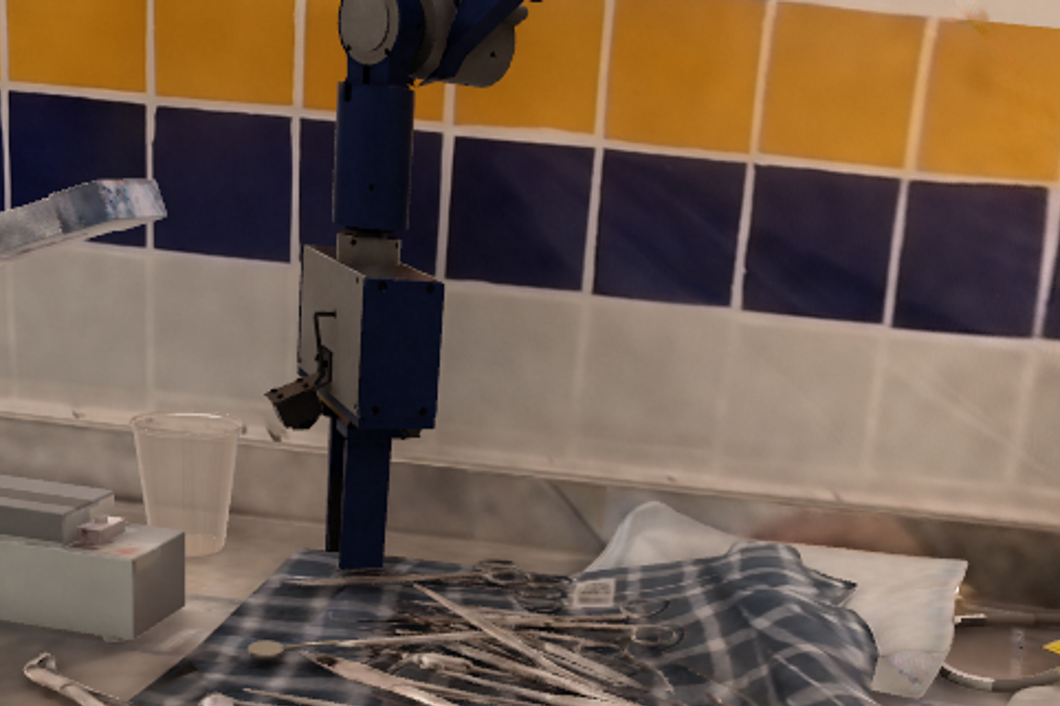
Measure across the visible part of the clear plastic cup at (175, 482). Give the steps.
Real span ≈ 5.7 cm
Edges: (140, 482), (232, 482)
Span in the image = 232 − 140 = 92 px
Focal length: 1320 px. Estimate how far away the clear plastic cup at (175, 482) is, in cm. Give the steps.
Distance from the camera = focal length × real span ÷ span in the image = 1320 × 5.7 ÷ 92 = 81.8 cm
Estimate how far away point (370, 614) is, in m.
0.79
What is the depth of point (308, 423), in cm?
78.3
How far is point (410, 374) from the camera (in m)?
0.73
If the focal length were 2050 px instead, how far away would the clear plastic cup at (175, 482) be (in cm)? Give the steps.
Distance from the camera = focal length × real span ÷ span in the image = 2050 × 5.7 ÷ 92 = 127.0 cm
